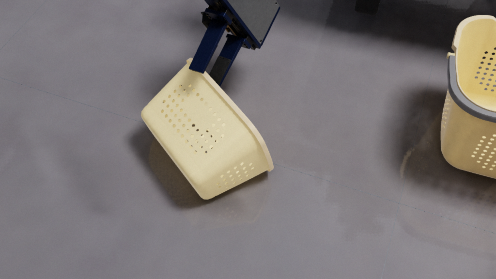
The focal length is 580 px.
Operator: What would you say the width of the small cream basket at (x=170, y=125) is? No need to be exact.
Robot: about 13cm
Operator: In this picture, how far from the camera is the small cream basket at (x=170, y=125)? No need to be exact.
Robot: about 91cm
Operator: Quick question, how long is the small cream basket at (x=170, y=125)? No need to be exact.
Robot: about 20cm
